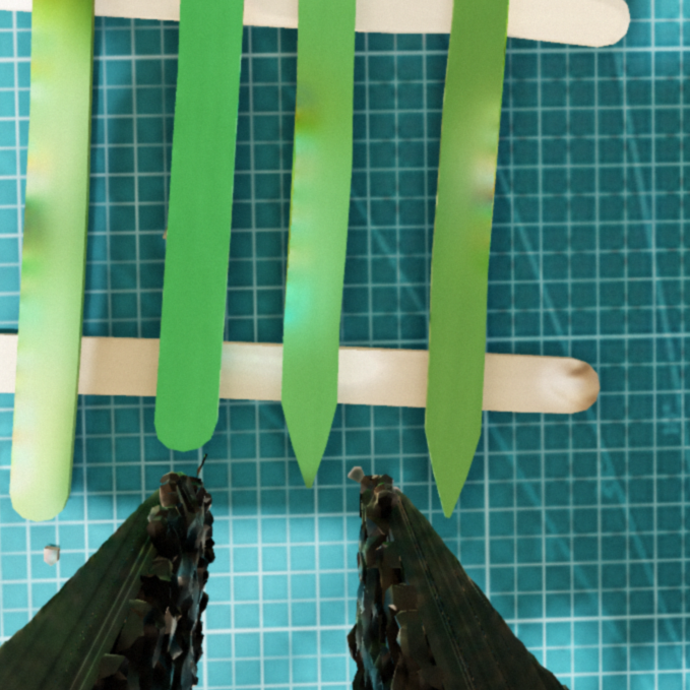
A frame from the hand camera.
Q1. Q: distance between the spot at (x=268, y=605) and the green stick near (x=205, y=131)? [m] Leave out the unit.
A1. 0.083

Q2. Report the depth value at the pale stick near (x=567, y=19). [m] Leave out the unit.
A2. 0.148

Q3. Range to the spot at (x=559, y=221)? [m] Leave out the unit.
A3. 0.156

